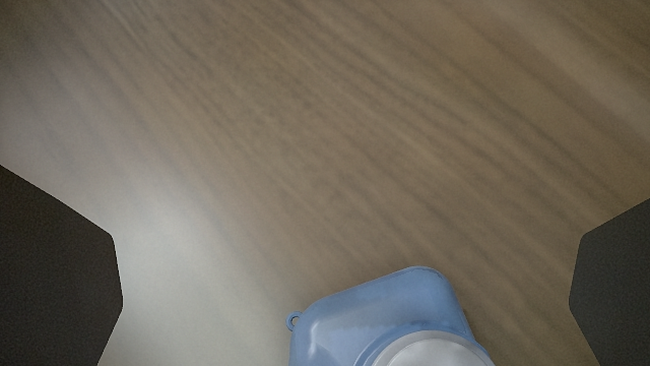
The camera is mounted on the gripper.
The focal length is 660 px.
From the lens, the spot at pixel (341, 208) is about 218 mm away.
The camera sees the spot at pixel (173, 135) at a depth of 232 mm.
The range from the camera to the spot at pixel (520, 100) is 230 mm.
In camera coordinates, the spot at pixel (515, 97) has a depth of 230 mm.
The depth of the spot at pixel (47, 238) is 68 mm.
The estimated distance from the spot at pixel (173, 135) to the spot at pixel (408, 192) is 84 mm.
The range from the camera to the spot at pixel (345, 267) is 211 mm.
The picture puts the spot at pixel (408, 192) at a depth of 219 mm.
